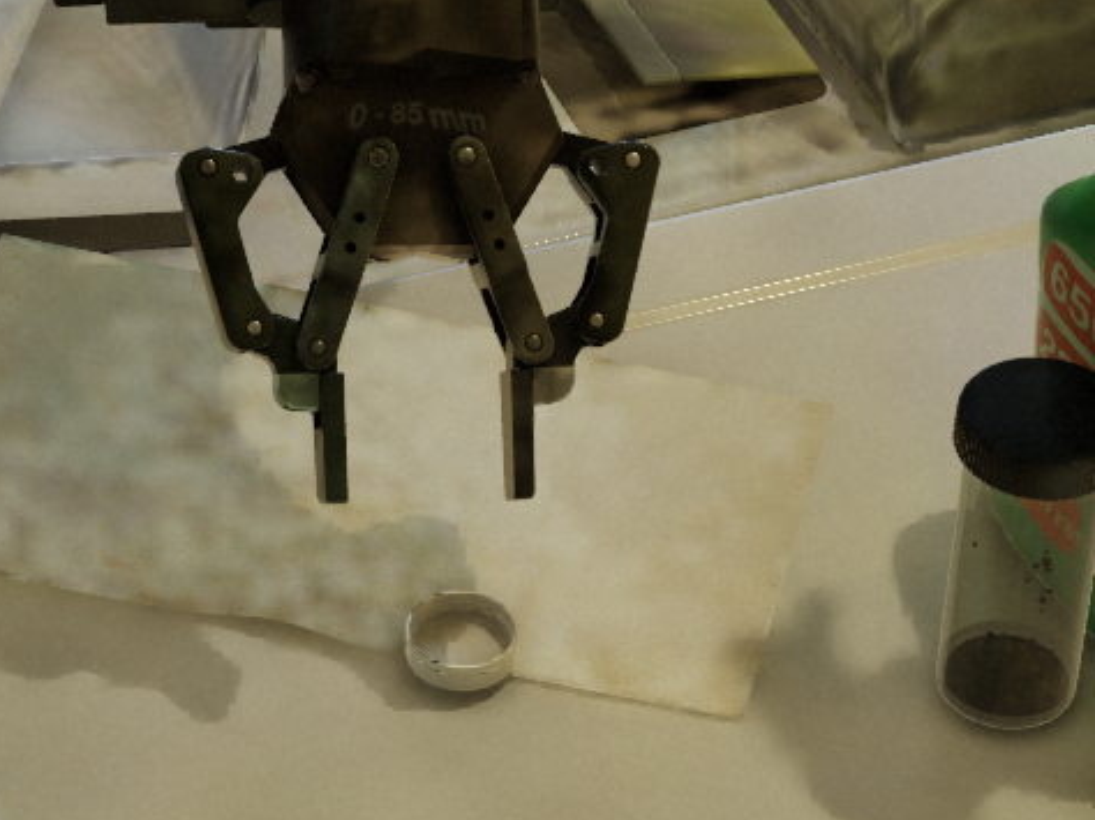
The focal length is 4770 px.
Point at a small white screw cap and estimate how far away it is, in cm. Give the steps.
Position in the image: (472, 643)
Endpoints: (406, 640), (516, 640)
Span in pixels = 516 − 406 = 110 px
True span ≈ 3.4 cm
Depth = focal length × true span / span in pixels = 4770 × 3.4 / 110 = 147.4 cm
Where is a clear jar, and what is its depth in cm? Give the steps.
Position in the image: (989, 645)
Endpoints: (945, 593), (1087, 611)
Span in pixels = √((1087 − 945)² + (611 − 593)²) = 143 px
True span ≈ 4.1 cm
Depth = focal length × true span / span in pixels = 4770 × 4.1 / 143 = 136.8 cm
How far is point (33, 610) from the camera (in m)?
1.430
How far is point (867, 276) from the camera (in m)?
1.554
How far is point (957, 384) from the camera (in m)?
1.514
